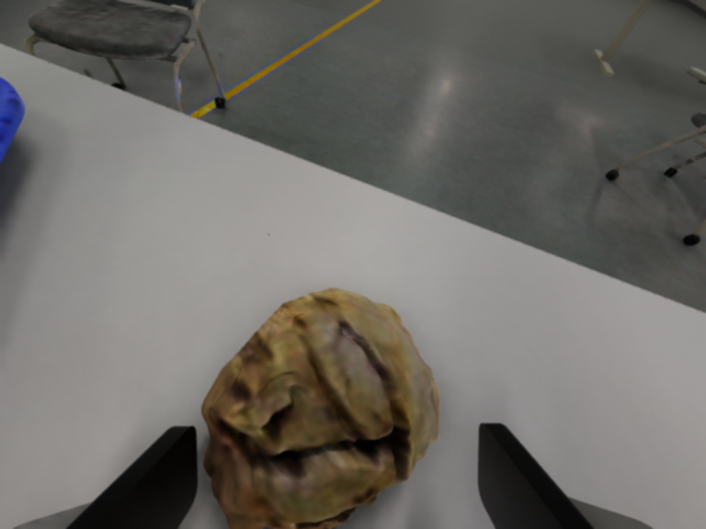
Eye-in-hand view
**Question:** Estimate how far from the lens the spot at (x=126, y=17) is. Use cm.
**Answer:** 115.2 cm.

**Question:** How long would a straight line from the spot at (x=156, y=193) to the spot at (x=126, y=17) be? Use cm.
**Answer:** 150.3 cm.

**Question:** distance from camera to the chair near (x=80, y=27)? Use cm.
**Answer:** 104.8 cm.

